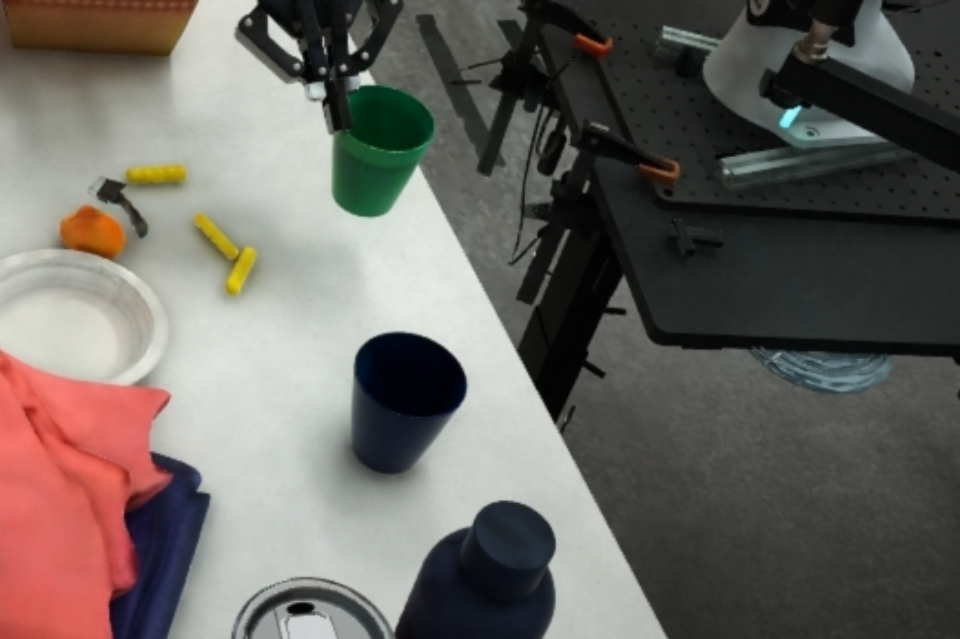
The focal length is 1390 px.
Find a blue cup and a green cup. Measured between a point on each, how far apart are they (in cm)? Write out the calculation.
Blue cup: at (407, 370), depth: about 100.2 cm
Green cup: at (370, 168), depth: about 104.0 cm
Offset in the image plane: about 15.2 cm
Depth offset = 104.0 - 100.2 = 3.8 cm
Straight-line distance = sqrt(offset in the image plane^2 + depth offset^2) = sqrt(15.2^2 + 3.8^2) = 15.7 cm
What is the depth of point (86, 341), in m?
1.030
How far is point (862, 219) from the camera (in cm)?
138.4
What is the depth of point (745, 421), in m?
2.341
